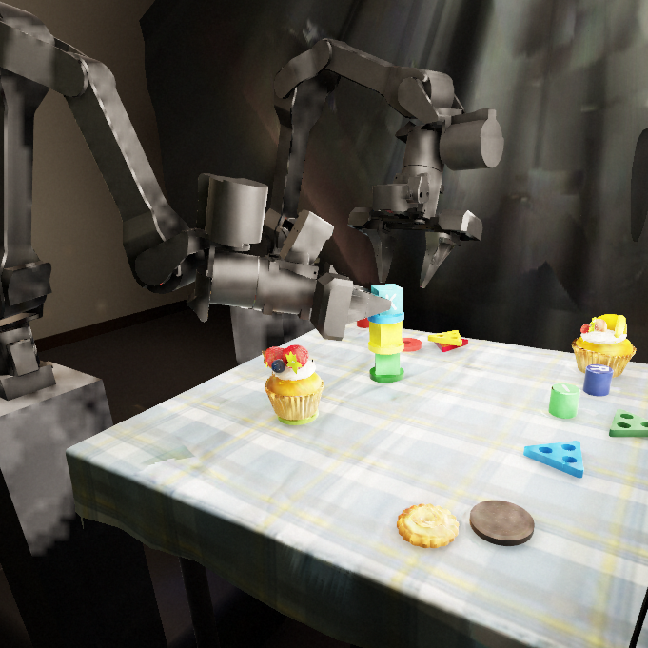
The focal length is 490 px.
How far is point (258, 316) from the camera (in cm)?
96.7
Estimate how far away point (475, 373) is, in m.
0.63
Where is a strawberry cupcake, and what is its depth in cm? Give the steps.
Pixel: (295, 369)
Edges: (291, 345), (297, 419)
Apparent size = √((297 - 291)² + (419 - 345)²) = 74 px
Real size ≈ 7.7 cm
Depth = focal length × real size / apparent size = 490 × 7.7 / 74 = 51.0 cm
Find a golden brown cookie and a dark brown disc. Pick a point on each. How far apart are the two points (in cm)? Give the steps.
Golden brown cookie: at (442, 526), depth ≈ 34.9 cm
Dark brown disc: at (499, 529), depth ≈ 34.8 cm
Difference in the image plane ≈ 3.9 cm
Depth difference = 34.9 - 34.8 = 0.1 cm
Total distance = √(difference in the image plane² + depth difference²) = √(3.9² + 0.1²) = 3.9 cm
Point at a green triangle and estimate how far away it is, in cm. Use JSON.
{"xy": [621, 418], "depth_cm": 49.1}
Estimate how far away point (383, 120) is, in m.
1.07
